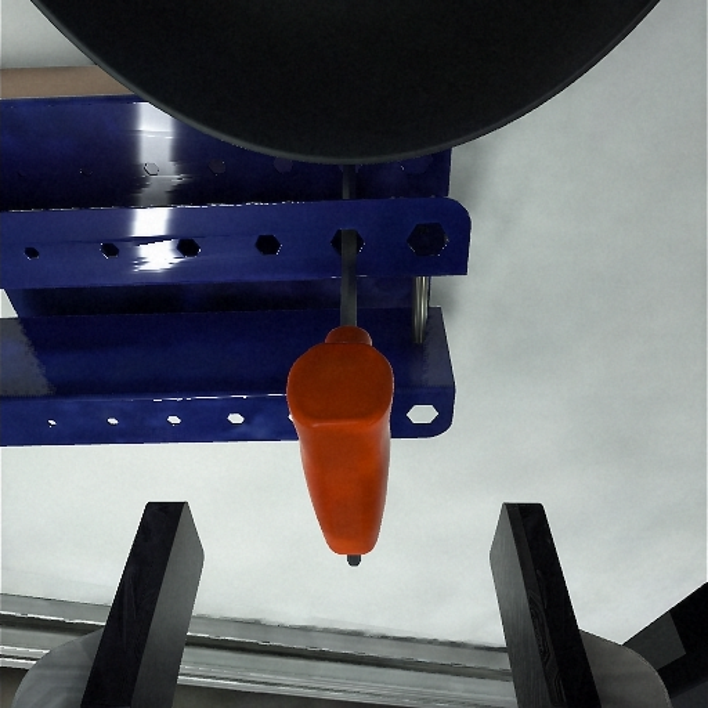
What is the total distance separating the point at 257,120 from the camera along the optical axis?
159mm

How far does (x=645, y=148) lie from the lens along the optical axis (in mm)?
227

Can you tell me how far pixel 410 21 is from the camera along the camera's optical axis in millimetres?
181

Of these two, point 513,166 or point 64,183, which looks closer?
point 64,183

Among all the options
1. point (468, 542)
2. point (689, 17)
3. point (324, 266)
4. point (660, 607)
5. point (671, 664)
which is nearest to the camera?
point (324, 266)

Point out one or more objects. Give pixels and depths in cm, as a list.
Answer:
- orange handled wrench [336, 440]: 10.7 cm

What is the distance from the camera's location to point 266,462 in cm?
35.1

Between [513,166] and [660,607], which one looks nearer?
[513,166]

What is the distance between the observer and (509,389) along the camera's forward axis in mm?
311

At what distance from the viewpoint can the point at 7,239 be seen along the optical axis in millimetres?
160

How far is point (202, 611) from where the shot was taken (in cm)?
47.7

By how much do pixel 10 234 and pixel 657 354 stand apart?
10.94 inches

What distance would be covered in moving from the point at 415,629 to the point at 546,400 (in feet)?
0.90

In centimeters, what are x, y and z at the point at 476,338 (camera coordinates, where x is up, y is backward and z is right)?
(0.8, -28.9, 5.9)

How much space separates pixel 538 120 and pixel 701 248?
0.317 feet

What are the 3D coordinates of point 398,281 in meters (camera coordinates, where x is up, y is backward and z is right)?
(0.032, -0.264, 0.020)

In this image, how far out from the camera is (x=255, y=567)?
430mm

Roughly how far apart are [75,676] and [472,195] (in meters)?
0.21
